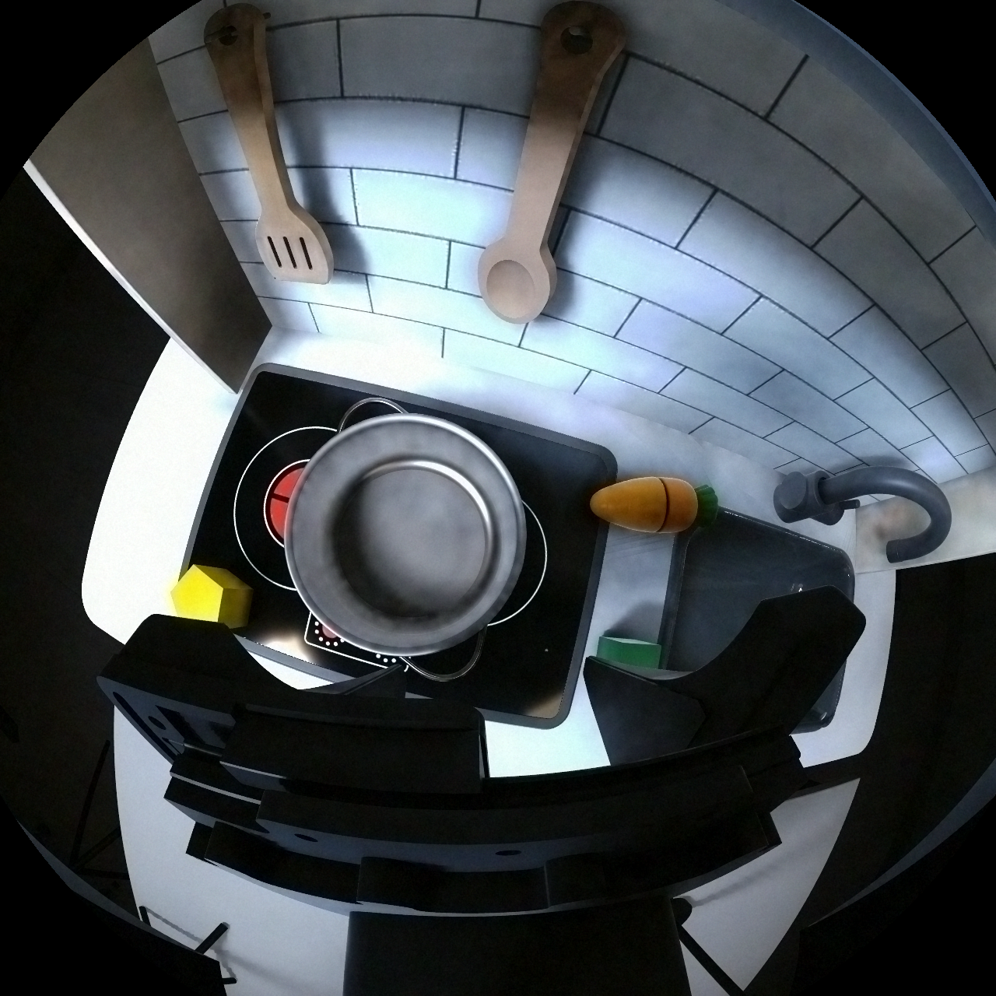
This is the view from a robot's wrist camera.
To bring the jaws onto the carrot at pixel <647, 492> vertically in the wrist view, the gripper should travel 1.2 inches up.
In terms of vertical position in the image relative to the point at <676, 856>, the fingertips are further up.
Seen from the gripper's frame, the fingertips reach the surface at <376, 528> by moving 2.7 inches left, 0.3 inches up and 4.0 inches forward.
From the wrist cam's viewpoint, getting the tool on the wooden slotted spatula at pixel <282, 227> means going up.
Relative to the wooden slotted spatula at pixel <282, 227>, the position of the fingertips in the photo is lower.
